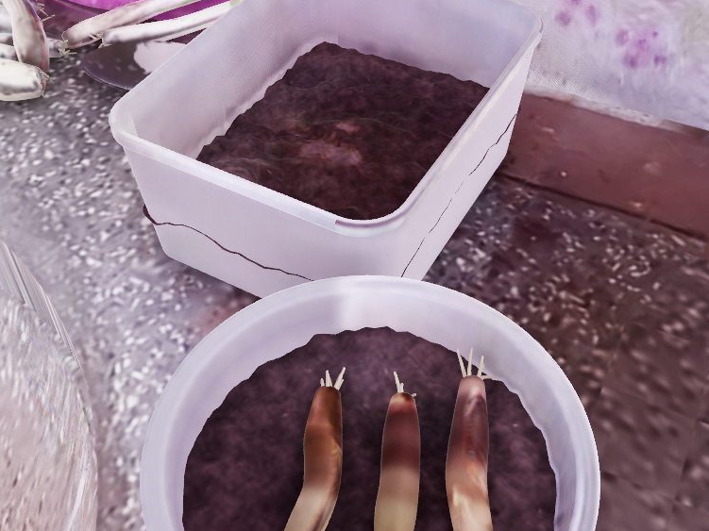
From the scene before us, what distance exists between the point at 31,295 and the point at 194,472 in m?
0.152

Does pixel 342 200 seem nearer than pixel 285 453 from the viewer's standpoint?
No

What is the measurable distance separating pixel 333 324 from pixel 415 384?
0.090ft

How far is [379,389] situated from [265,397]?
3.0 cm

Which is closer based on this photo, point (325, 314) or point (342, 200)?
point (325, 314)

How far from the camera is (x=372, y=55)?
34.0 centimetres

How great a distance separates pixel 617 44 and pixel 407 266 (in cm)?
16.7

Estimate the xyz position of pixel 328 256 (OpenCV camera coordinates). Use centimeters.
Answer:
(-0.8, -0.3, 24.0)

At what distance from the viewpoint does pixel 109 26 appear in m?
0.384

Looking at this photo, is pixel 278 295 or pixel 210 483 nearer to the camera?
pixel 210 483

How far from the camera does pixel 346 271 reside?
241 mm

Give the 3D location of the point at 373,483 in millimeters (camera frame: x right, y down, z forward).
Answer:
(4, 52, 197)

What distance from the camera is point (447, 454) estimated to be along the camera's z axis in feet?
0.644

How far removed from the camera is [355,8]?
33.1cm

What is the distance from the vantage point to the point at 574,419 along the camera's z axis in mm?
192

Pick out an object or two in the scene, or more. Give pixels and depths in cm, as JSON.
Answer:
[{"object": "brownish stalk", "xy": [464, 478], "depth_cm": 18.7}]

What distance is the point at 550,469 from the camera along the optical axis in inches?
7.85

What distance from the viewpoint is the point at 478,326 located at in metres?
0.213
